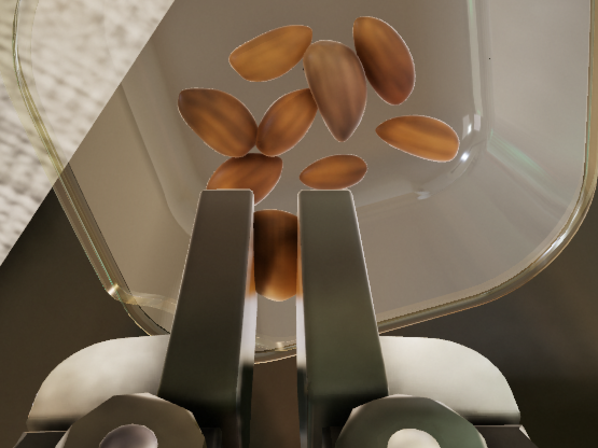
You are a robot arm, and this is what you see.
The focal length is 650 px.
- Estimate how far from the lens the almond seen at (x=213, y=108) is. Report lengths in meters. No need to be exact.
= 0.13
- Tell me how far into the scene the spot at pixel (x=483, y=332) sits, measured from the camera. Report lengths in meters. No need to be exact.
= 0.18
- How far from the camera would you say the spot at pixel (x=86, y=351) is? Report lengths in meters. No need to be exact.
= 0.06
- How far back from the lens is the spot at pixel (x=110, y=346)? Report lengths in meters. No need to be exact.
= 0.06
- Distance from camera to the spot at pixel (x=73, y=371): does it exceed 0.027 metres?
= yes
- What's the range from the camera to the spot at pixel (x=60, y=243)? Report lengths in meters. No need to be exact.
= 0.15
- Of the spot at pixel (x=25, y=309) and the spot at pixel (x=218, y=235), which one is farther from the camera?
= spot at pixel (x=25, y=309)
